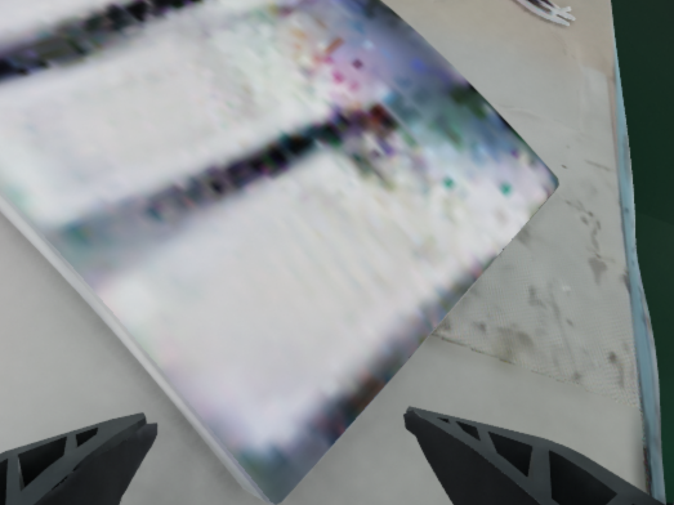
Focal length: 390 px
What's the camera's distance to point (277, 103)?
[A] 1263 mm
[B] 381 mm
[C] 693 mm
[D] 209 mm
[D] 209 mm

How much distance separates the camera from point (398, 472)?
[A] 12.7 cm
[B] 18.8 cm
[B] 18.8 cm

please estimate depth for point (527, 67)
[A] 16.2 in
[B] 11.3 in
[A] 16.2 in

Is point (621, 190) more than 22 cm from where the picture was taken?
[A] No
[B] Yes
[B] Yes

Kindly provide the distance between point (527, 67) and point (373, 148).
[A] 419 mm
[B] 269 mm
[B] 269 mm

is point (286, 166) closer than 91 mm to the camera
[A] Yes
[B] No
[B] No

